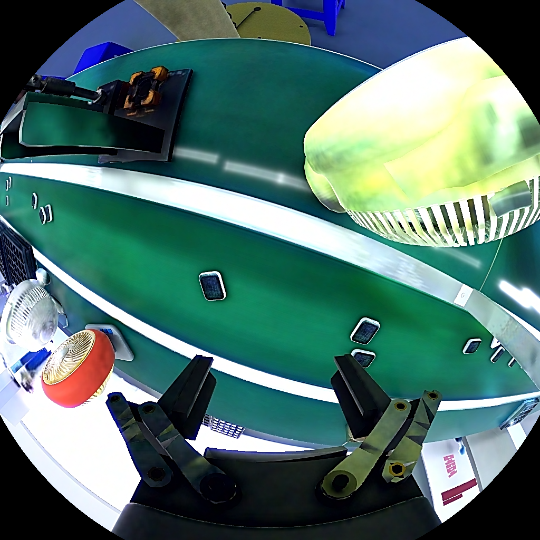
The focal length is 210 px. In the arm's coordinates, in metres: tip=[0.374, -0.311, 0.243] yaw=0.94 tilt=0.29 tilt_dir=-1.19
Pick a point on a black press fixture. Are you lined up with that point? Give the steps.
Black press fixture: pixel (98, 129)
Where the gripper would land: (290, 272)
Offset right in the picture: about -0.187 m
Offset up in the picture: about 0.202 m
Picture right, in the arm's axes = (cos(yaw), sin(yaw)) = (cos(0.94), sin(0.94)) = (0.590, 0.808)
Picture up, in the arm's axes = (-sin(yaw), cos(yaw)) = (-0.808, 0.590)
Move = offset right * picture right + offset up * picture up = -0.187 * (0.590, 0.808) + 0.202 * (-0.808, 0.590) = (-0.274, -0.032) m
Target = tip + move = (0.374, -0.311) + (-0.274, -0.032) = (0.100, -0.343) m
Distance to move = sqrt((-0.274)^2 + (-0.032)^2) = 0.276 m
Lined up (within 0.02 m)? 0.276 >= 0.02, so no
